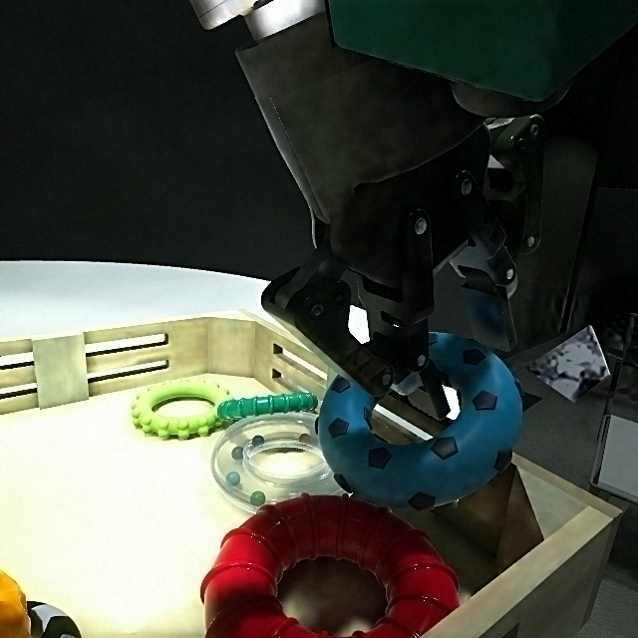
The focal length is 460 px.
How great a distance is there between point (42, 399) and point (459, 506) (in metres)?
0.27

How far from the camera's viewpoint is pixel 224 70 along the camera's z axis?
1382 millimetres

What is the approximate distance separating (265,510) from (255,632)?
0.06 m

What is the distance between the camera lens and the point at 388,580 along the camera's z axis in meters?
0.18

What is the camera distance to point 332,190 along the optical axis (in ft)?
0.48

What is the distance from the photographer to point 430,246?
0.552 feet

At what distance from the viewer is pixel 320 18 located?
11.4cm

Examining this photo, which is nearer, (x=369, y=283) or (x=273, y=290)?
(x=273, y=290)

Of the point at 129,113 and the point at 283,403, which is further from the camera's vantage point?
the point at 129,113

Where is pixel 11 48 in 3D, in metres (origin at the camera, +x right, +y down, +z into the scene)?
(-0.694, -0.611, 1.045)

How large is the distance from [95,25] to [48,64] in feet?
0.51

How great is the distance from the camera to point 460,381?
0.21 meters

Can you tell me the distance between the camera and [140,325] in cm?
33.8

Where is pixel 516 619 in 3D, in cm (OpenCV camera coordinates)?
(5.7, 8.6, 13.3)

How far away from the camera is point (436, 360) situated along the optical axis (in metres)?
0.23

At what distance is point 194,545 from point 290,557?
1.92 inches

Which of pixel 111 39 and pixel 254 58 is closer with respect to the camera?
pixel 254 58
